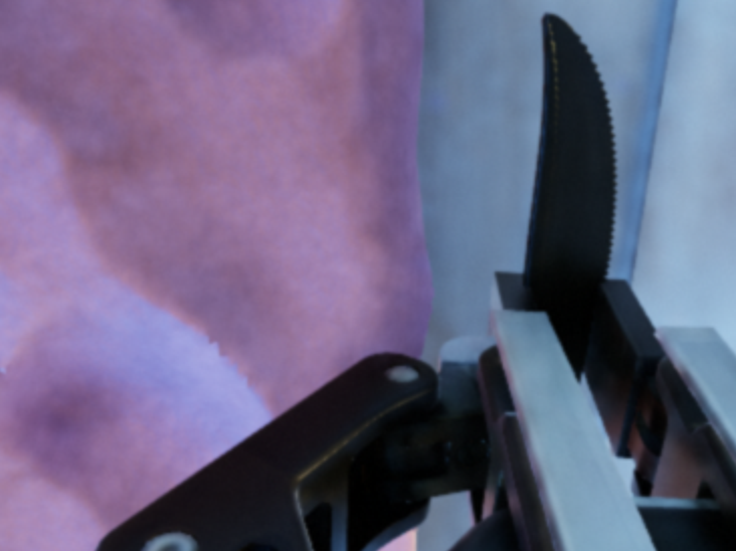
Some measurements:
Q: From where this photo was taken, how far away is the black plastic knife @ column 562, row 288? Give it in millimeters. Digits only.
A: 158
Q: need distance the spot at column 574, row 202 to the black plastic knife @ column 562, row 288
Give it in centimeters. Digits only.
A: 1.8
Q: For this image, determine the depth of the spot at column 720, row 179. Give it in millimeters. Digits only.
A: 191
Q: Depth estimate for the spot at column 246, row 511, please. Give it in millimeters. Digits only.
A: 89
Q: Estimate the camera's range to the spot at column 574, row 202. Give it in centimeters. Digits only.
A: 15.2
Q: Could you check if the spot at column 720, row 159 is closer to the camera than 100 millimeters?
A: No
